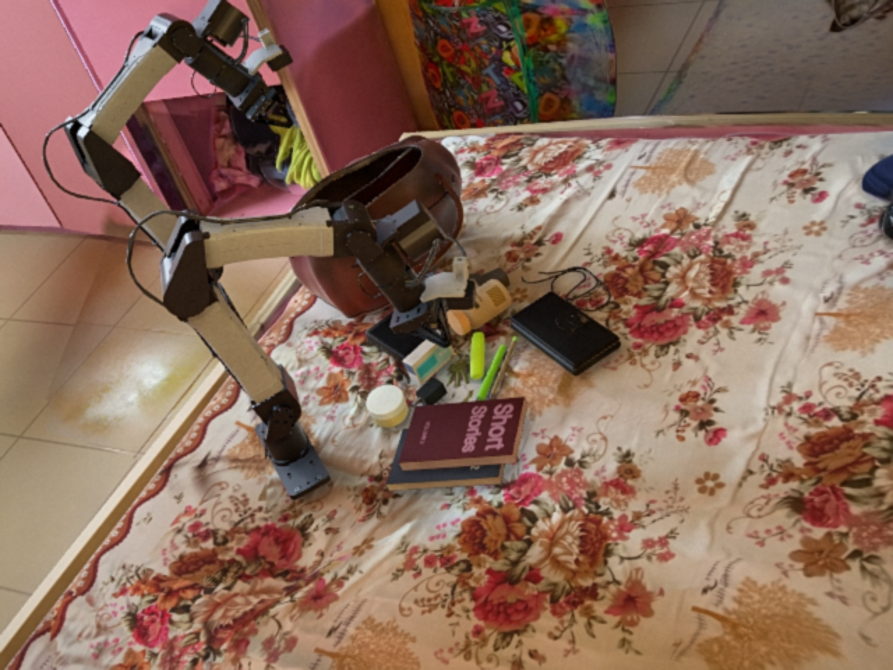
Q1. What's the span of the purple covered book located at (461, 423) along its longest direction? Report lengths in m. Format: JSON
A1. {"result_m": 0.19}

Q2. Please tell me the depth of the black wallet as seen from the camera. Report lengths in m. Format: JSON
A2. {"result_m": 1.92}

